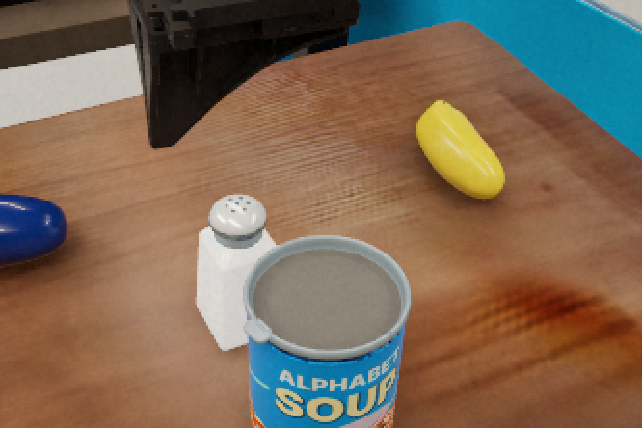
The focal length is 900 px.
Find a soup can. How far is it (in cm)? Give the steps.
Location: (357, 307)
Edge pixels: (242, 297), (410, 297)
Span in the image = 410 - 242 = 168 px
Real span ≈ 6.7 cm
Depth = focal length * real span / span in the image = 900 * 6.7 / 168 = 35.9 cm
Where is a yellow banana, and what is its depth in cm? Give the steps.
Location: (454, 141)
Edge pixels: (437, 170), (480, 136)
Span in the image = sqrt((480 - 437)^2 + (170 - 136)^2) = 55 px
Real span ≈ 3.2 cm
Depth = focal length * real span / span in the image = 900 * 3.2 / 55 = 52.4 cm
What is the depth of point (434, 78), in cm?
64.5
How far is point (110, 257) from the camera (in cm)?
49.8
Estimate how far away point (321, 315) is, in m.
0.361
